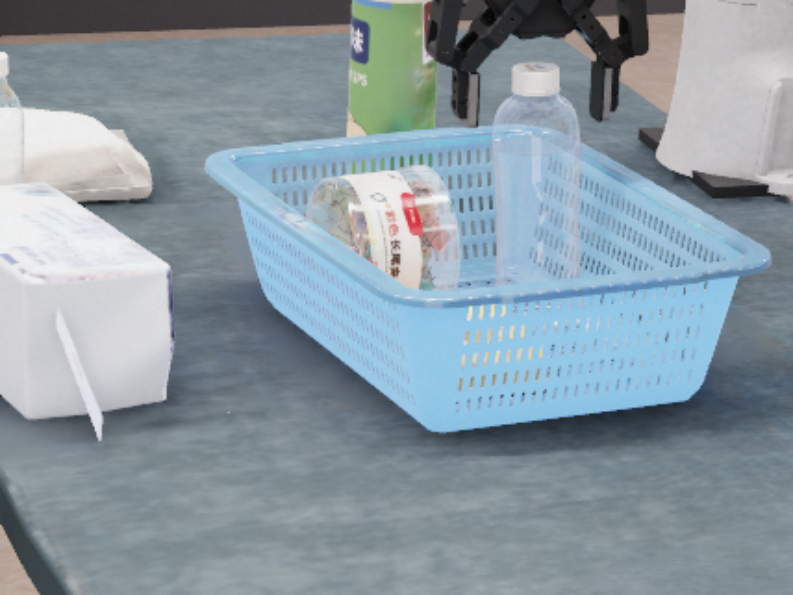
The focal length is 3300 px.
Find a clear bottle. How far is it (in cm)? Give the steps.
Position in the image: (530, 251)
Opposite edges: (496, 189), (577, 189)
Size in pixels = 577 − 496 = 81 px
True size ≈ 5.4 cm
Depth = focal length × true size ÷ size in pixels = 3300 × 5.4 ÷ 81 = 220.0 cm
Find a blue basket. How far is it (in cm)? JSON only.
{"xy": [373, 312], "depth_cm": 203.1}
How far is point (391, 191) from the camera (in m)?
2.175
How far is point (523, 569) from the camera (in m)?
1.820
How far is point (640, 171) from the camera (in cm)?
260.1
